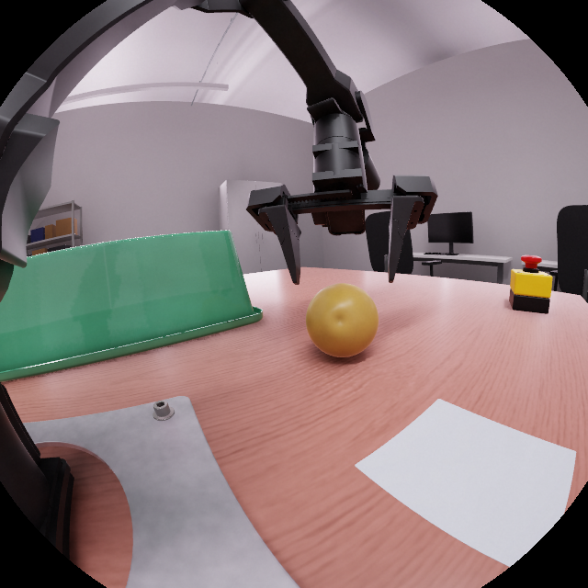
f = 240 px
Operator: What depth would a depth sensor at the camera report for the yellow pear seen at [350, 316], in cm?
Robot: 17.1 cm
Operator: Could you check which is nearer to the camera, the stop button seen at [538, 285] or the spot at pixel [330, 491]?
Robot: The spot at pixel [330, 491]
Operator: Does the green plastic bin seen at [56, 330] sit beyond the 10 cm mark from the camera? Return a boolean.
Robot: True
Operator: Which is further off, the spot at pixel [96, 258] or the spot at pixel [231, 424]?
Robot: The spot at pixel [96, 258]
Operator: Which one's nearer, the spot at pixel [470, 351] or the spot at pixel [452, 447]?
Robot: The spot at pixel [452, 447]
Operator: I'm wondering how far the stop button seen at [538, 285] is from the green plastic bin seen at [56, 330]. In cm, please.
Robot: 62.6 cm
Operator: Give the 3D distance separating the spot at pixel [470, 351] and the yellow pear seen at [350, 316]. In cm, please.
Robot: 12.8 cm
